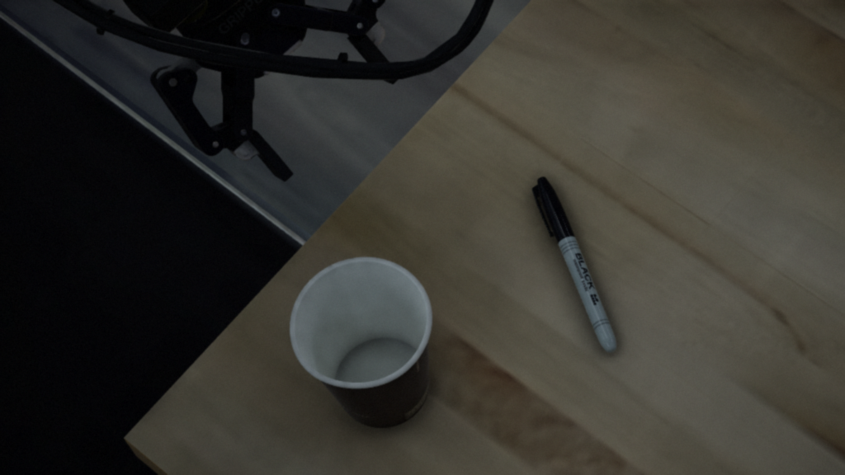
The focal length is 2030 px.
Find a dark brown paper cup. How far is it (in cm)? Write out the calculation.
Pixel: (371, 306)
Opposite edges: (290, 338), (428, 345)
Size in pixels = sqrt((428 - 290)^2 + (345 - 338)^2) = 138 px
Real size ≈ 8.6 cm
Distance = focal length * real size / size in pixels = 2030 * 8.6 / 138 = 126.5 cm
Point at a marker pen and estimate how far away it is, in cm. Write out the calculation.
Pixel: (610, 345)
Opposite edges: (565, 237), (613, 351)
Size in pixels = sqrt((613 - 565)^2 + (351 - 237)^2) = 124 px
Real size ≈ 8.7 cm
Distance = focal length * real size / size in pixels = 2030 * 8.7 / 124 = 142.4 cm
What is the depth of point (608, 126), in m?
1.410
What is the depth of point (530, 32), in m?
1.452
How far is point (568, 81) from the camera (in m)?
1.430
